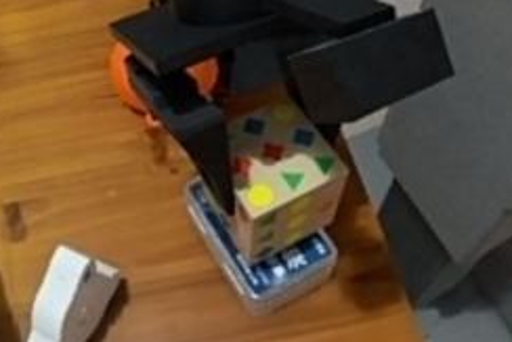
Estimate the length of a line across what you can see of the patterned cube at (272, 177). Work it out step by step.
Physical size ≈ 7.6 cm
Edges: (236, 119), (308, 234)
Apparent size = sqrt((308 - 236)^2 + (234 - 119)^2) = 136 px
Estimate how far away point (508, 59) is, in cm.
36.3
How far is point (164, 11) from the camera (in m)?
0.236
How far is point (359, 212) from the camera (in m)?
0.359
